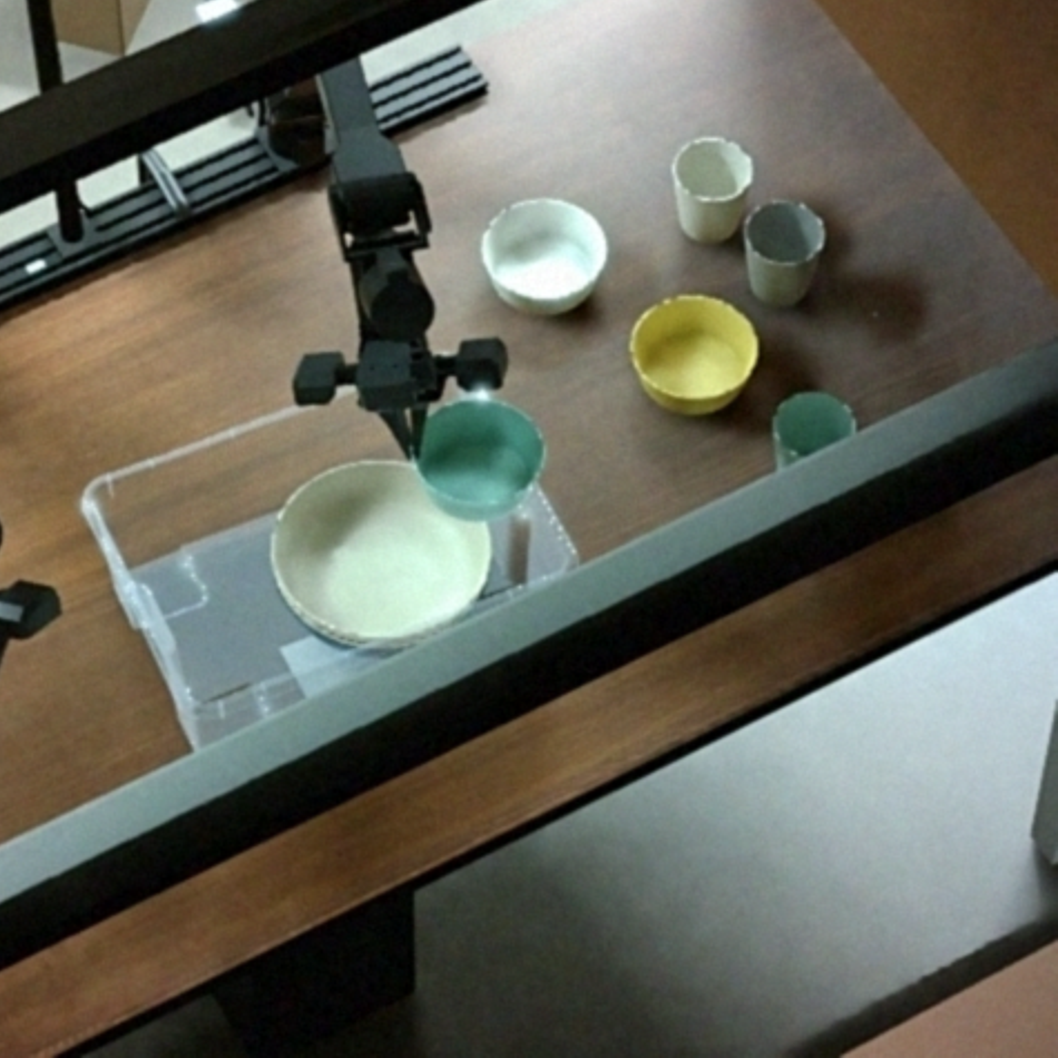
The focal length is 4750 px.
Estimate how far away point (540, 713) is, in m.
4.334
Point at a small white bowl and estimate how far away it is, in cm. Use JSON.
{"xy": [546, 275], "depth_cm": 460.7}
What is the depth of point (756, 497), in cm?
399.2
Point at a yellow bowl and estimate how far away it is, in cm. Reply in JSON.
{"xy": [696, 357], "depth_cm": 454.8}
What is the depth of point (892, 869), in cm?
508.3
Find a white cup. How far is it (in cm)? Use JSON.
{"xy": [713, 212], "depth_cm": 457.0}
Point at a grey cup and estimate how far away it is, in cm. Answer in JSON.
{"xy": [791, 259], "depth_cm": 460.3}
